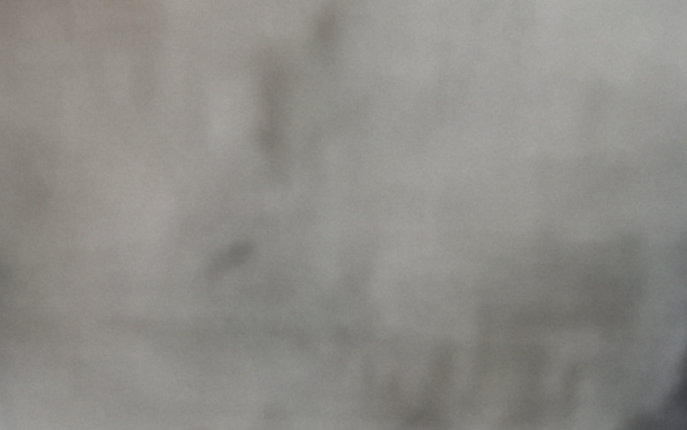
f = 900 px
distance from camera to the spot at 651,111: 6.1 cm
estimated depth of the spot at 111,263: 7.0 cm
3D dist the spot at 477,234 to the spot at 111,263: 2.8 cm
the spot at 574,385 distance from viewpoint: 7.3 cm
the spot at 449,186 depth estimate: 6.5 cm
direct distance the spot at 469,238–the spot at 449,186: 0.5 cm
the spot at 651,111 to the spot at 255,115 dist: 2.7 cm
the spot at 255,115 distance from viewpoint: 6.3 cm
